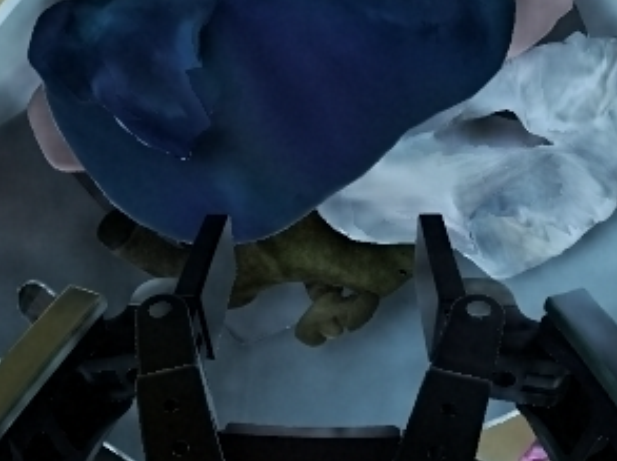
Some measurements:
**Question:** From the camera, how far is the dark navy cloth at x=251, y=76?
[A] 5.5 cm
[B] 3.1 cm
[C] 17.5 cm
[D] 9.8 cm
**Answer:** C

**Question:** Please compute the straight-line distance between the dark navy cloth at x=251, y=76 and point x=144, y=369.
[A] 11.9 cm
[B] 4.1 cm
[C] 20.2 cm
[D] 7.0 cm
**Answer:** A

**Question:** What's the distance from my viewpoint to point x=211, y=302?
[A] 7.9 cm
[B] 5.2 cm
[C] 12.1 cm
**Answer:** C

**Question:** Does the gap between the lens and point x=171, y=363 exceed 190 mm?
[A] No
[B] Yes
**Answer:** A

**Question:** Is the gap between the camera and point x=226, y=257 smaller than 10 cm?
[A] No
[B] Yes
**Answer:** A

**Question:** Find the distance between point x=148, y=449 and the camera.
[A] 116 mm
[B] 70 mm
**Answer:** B

